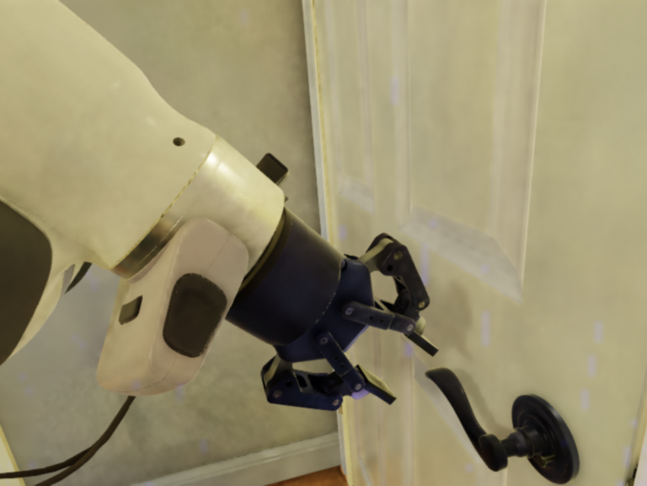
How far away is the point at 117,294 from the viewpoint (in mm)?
195

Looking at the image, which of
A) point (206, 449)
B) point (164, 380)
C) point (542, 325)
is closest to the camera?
point (164, 380)

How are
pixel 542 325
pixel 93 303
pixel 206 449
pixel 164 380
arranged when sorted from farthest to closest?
pixel 206 449
pixel 93 303
pixel 542 325
pixel 164 380

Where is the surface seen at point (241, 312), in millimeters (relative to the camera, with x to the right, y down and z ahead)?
(-43, 37, 199)

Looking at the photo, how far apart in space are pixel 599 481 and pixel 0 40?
395 mm

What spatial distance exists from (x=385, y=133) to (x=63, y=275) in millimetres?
442

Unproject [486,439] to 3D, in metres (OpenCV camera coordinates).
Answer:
(0.127, 0.152, 0.285)

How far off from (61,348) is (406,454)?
926 mm

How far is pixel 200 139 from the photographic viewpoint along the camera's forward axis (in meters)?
0.173

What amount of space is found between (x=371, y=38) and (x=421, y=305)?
43.3cm

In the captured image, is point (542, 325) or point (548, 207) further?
point (542, 325)

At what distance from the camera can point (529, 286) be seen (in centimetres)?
28.9

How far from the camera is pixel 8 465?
1059 mm

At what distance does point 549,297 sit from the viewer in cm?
27.0

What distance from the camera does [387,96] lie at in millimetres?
507

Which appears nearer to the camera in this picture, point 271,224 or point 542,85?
point 271,224

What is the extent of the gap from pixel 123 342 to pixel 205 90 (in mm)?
890

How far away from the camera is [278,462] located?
4.152 ft

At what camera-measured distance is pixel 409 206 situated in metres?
0.514

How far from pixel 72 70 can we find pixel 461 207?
1.071 feet

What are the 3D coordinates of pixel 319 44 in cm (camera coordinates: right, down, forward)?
(-0.8, -44.8, 83.8)

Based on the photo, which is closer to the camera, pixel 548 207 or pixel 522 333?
pixel 548 207

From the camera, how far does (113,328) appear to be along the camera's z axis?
18.0cm
